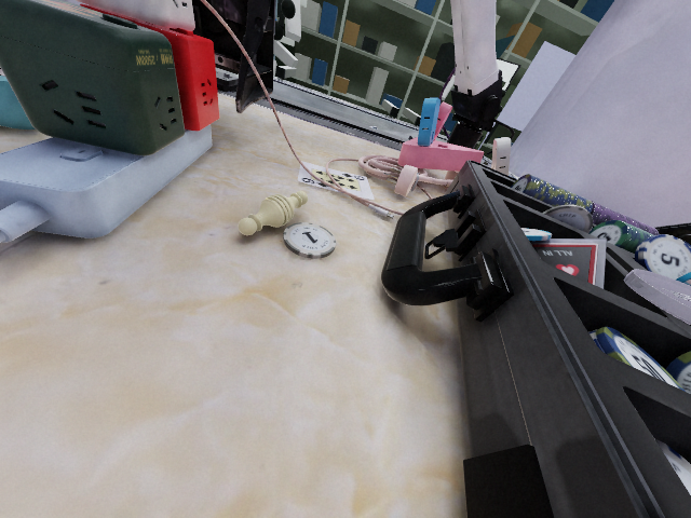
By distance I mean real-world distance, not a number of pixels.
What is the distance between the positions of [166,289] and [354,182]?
223mm

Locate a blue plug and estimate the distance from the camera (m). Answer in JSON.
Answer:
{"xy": [428, 134], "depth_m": 0.307}

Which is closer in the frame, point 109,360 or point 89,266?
point 109,360

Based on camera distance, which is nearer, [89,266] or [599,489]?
[599,489]

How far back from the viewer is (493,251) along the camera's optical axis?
0.396 ft

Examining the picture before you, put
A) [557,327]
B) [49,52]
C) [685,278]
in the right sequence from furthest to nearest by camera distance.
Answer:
[685,278], [49,52], [557,327]

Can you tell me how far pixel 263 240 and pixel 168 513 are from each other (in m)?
0.126

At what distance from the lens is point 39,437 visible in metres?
0.066

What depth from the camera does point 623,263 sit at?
163 mm

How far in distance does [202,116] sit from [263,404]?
22.4 cm

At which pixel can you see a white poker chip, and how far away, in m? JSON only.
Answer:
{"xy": [306, 233], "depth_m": 0.170}

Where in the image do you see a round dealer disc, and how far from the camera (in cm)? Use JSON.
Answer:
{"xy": [679, 300], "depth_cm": 11.0}

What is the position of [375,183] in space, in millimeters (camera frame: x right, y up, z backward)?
(40, 100, -302)

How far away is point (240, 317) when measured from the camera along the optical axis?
0.362 feet

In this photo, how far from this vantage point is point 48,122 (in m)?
0.120

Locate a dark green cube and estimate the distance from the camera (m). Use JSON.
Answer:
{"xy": [79, 95], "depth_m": 0.115}

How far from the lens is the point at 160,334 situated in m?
0.095

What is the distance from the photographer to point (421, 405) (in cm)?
10.4

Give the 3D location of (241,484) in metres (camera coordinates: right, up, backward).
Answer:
(-0.032, -0.070, -0.070)

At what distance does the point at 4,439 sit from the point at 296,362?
0.274ft

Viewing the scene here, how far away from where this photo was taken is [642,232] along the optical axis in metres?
0.190
